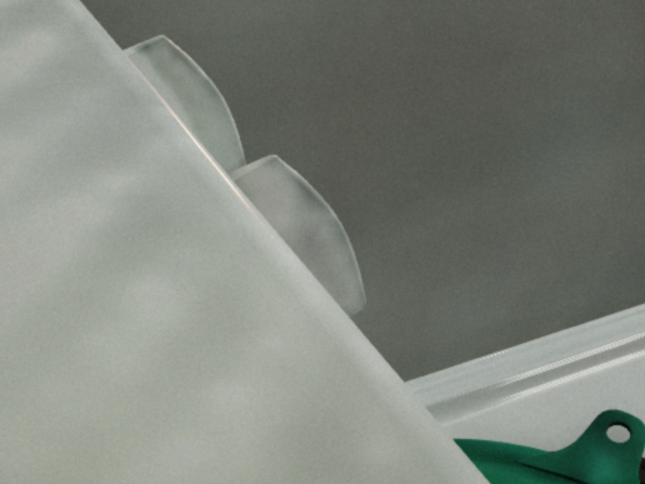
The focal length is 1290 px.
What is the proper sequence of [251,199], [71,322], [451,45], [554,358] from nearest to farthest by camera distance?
[71,322]
[251,199]
[554,358]
[451,45]

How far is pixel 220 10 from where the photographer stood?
0.665m

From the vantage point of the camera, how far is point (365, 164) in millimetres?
762

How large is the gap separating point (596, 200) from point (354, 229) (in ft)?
0.623

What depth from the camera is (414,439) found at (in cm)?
16.2

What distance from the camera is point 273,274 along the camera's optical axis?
19.2 cm

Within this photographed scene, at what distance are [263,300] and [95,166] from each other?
0.049m

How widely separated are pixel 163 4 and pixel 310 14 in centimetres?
8.5

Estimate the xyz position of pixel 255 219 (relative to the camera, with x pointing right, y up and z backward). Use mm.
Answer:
(-11, 4, -206)

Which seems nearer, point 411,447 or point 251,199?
point 411,447

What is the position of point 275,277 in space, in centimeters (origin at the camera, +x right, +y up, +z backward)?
(-0.7, -0.5, -19.2)

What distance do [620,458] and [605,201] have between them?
0.422 meters

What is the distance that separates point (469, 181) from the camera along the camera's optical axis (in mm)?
809

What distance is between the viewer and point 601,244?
898mm

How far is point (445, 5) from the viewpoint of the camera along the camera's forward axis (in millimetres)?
730

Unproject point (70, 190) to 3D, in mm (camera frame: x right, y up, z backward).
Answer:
(-41, 8, -213)

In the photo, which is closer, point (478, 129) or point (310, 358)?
point (310, 358)

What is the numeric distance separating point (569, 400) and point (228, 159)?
237mm

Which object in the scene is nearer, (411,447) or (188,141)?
(411,447)

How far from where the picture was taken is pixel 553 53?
78.6cm

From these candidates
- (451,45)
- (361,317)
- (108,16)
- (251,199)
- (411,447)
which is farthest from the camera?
(361,317)

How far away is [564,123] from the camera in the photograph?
0.821m
